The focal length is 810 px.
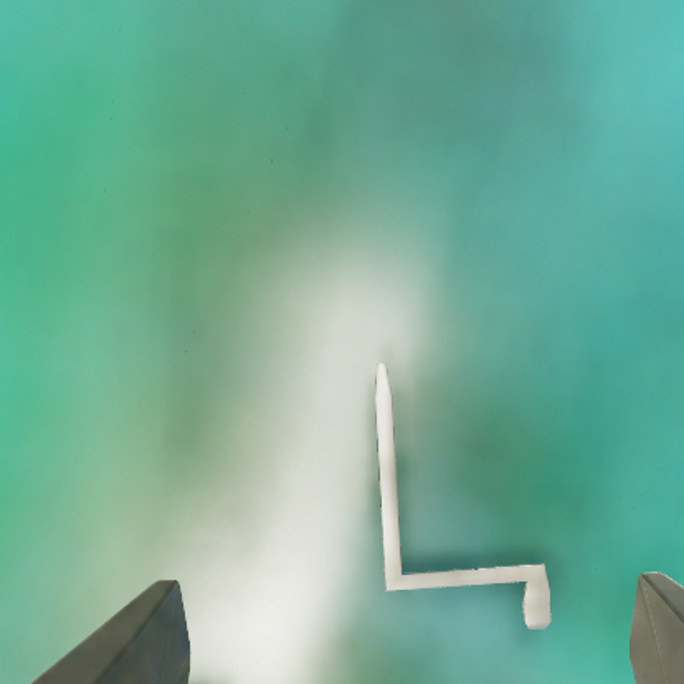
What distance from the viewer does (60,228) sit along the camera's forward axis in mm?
137

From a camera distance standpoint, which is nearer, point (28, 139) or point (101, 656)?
point (101, 656)

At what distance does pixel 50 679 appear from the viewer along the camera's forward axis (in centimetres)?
7.8

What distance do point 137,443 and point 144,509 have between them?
1.3 centimetres

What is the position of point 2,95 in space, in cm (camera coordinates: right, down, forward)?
(-5.6, -4.1, 13.2)

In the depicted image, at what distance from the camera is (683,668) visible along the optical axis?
8.7 cm

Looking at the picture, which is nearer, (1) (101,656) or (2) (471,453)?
(1) (101,656)

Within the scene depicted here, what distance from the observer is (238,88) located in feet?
0.43

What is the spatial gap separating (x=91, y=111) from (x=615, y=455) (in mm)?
107

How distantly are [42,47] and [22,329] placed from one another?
47 mm

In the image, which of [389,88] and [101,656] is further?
[389,88]

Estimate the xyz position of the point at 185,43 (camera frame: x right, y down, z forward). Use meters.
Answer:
(-0.025, -0.048, 0.129)

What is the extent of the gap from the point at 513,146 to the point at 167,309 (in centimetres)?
6.4

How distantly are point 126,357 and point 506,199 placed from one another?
71mm

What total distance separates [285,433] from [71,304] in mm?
43

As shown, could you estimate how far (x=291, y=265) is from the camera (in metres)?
0.14

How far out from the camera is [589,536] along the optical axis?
0.478ft

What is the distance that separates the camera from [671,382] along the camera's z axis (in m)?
0.14

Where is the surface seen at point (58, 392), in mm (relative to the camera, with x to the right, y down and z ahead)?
(-50, 9, 144)

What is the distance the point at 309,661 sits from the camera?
154mm

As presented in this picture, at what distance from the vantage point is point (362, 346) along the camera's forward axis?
13.9 cm
